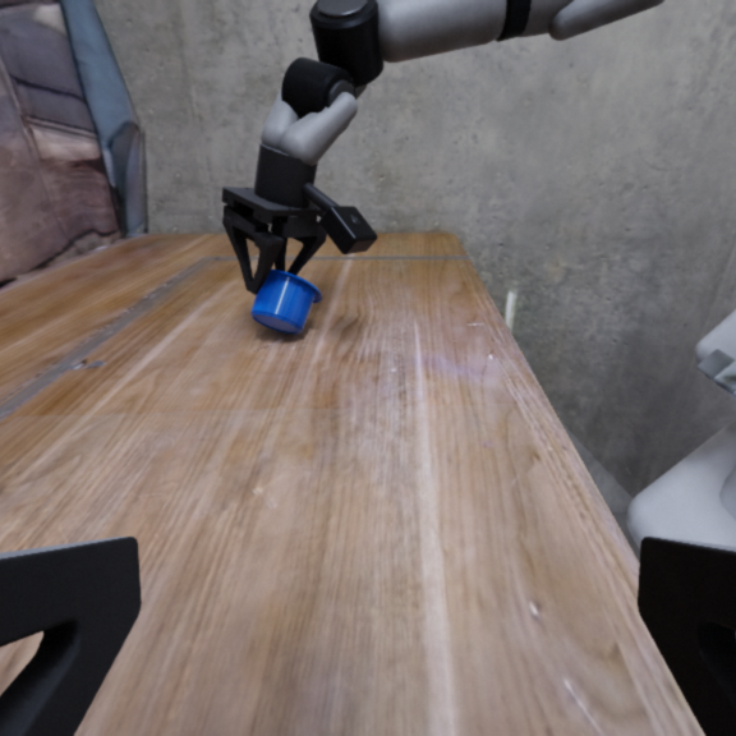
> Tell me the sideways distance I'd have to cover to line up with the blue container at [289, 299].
Left by 10.5 cm
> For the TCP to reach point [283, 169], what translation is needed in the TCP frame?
Left by 9.9 cm, up by 19.0 cm, forward by 34.8 cm
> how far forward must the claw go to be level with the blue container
39.0 cm
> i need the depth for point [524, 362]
44.1 cm
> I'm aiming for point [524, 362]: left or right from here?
Right
